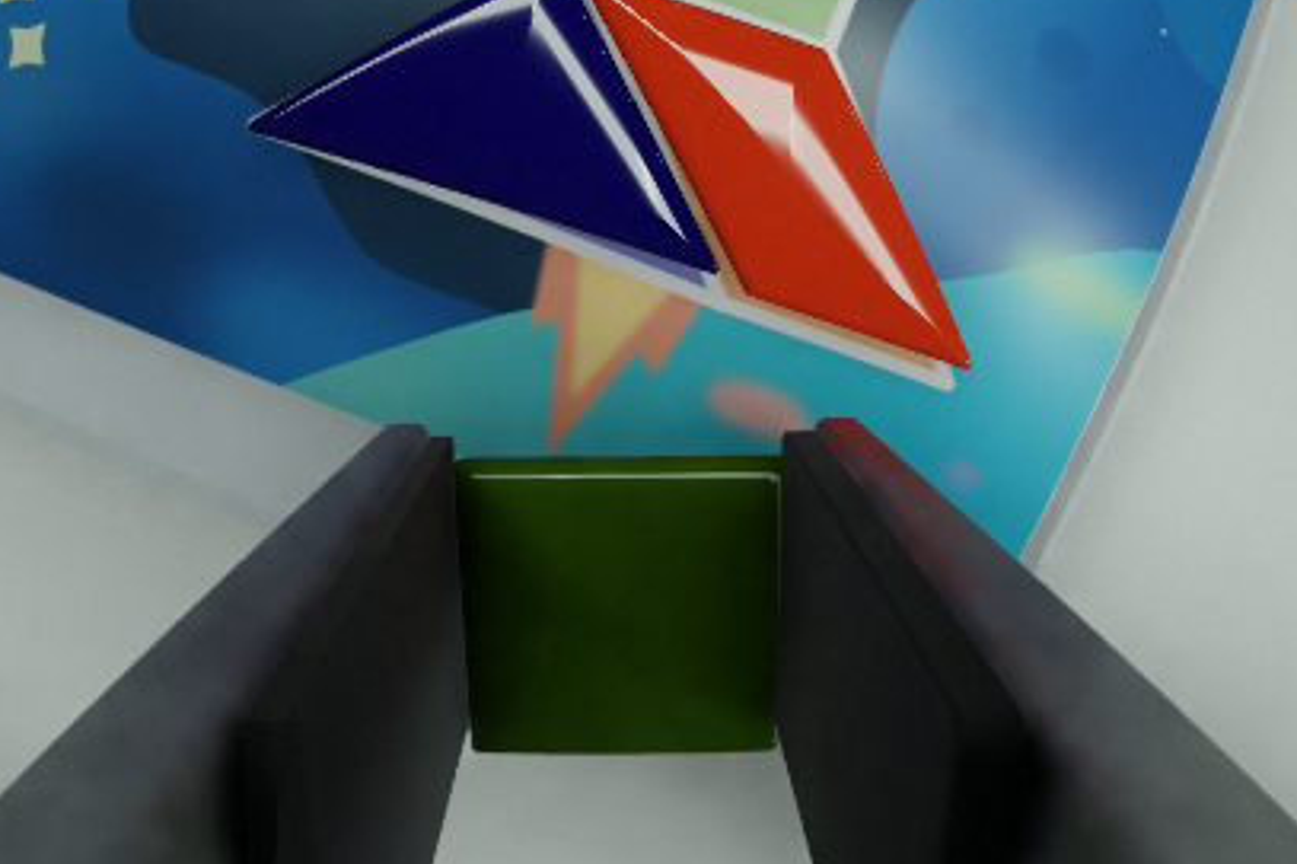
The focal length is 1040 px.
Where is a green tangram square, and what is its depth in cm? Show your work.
Position in the image: (651, 639)
Edges: (462, 605), (779, 605)
Span in the image = 779 - 462 = 317 px
Real span ≈ 2.9 cm
Depth = focal length * real span / span in the image = 1040 * 2.9 / 317 = 9.5 cm
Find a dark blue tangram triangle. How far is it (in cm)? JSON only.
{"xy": [521, 74], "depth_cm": 11.1}
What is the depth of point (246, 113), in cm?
11.6
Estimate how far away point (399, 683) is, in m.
0.066
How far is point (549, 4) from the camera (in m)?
0.110
